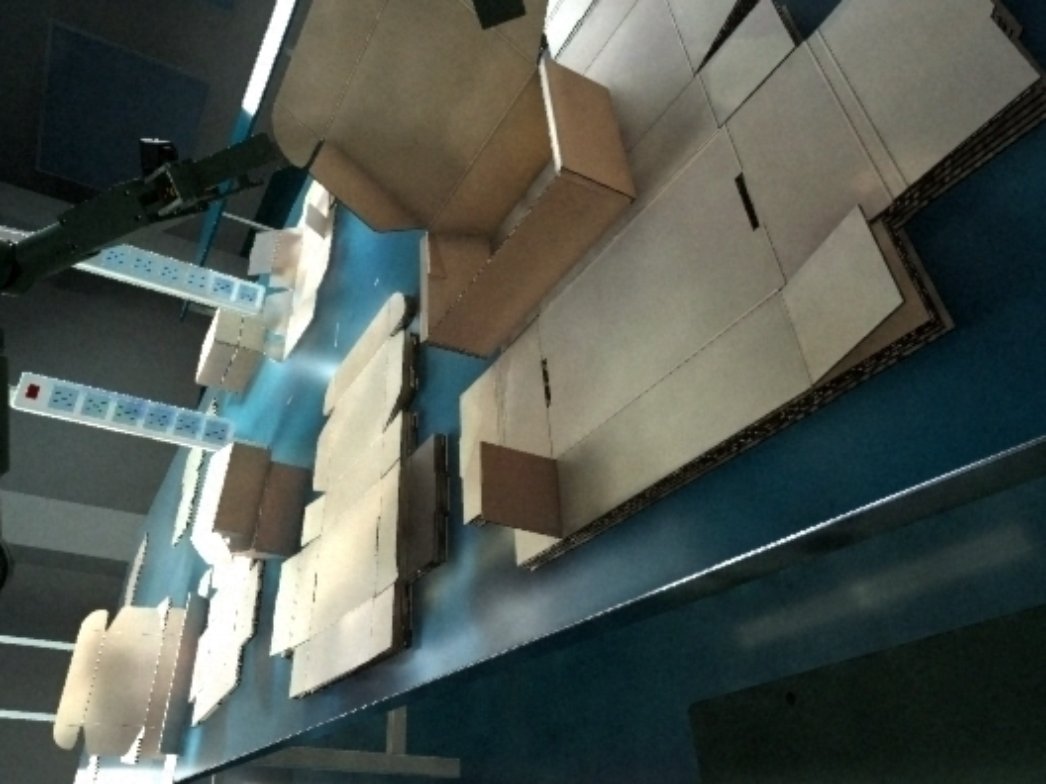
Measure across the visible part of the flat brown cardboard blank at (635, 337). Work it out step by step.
Physical span ~ 30.2 cm
Endpoints: (519, 528), (842, 0)
Span in the image = sqrt((842 - 519)**2 + (528 - 0)**2) = 619 px
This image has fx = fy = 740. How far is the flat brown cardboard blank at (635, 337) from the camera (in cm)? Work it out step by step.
Depth = focal length * physical span / span in the image = 740 * 30.2 / 619 = 36.1 cm
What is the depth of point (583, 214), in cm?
44.9
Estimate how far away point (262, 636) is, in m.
1.00
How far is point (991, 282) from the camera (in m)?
0.26
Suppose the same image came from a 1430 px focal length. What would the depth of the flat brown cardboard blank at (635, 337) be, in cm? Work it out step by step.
Depth = focal length * physical span / span in the image = 1430 * 30.2 / 619 = 69.8 cm
